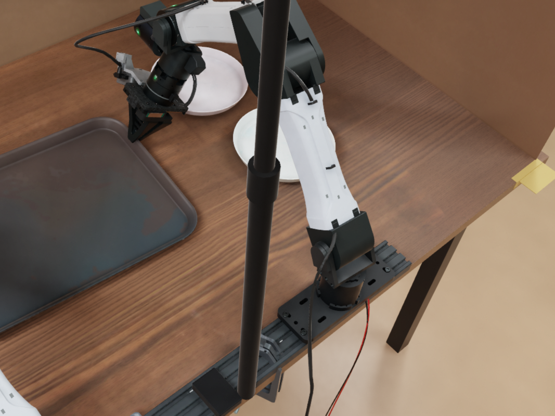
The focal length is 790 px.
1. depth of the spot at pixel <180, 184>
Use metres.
The spot at pixel <180, 184> sits about 1.35 m away.
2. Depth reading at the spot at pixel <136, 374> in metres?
The spot at pixel <136, 374> sits about 1.12 m away.
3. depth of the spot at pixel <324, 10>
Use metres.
Its depth is about 1.72 m.
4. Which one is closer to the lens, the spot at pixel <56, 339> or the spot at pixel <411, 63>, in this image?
Pretty sure it's the spot at pixel <56, 339>.
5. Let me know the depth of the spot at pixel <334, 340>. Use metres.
Estimated at 2.08 m.
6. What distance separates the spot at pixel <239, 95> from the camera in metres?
Around 1.50 m.
